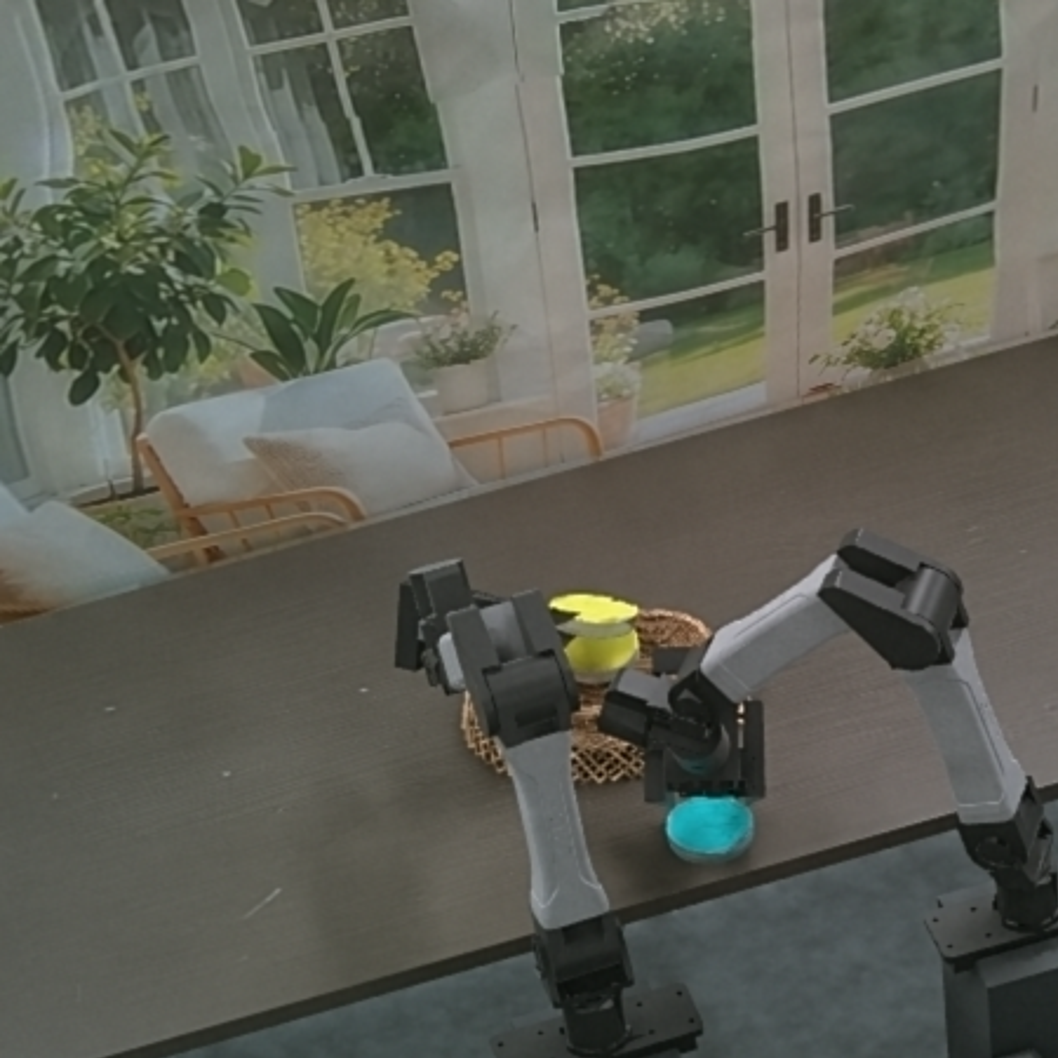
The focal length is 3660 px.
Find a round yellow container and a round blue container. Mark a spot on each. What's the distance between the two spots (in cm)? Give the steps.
Round yellow container: pixel (607, 624), depth ≈ 381.3 cm
Round blue container: pixel (722, 819), depth ≈ 374.8 cm
Offset across the image ≈ 23.2 cm
Depth offset = 381.3 − 374.8 = 6.5 cm
Straight-line distance = √(offset across the image² + depth offset²) = √(23.2² + 6.5²) = 24.1 cm
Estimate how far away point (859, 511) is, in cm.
417.0
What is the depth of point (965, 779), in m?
3.496
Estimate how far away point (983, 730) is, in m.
3.465
